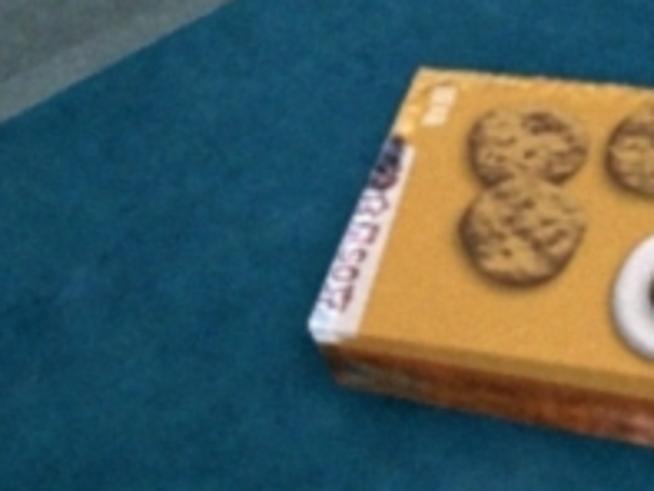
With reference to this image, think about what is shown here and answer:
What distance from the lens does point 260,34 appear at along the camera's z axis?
0.356m

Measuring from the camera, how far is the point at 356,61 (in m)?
0.339

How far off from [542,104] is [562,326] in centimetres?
6.9

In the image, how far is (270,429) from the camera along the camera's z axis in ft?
0.852

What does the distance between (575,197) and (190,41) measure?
0.146m

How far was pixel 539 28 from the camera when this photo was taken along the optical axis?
33.4cm

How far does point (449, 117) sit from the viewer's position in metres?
0.286

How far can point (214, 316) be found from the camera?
11.22 inches

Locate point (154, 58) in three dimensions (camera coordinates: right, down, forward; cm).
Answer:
(-4.9, -5.5, 35.8)

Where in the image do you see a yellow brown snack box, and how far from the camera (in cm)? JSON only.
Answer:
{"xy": [605, 227], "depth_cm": 25.3}

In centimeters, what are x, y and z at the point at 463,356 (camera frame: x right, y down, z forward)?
(2.8, 2.3, 24.0)

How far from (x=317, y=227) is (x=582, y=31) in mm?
98

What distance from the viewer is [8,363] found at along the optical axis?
0.288 metres

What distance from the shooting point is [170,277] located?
0.297 metres
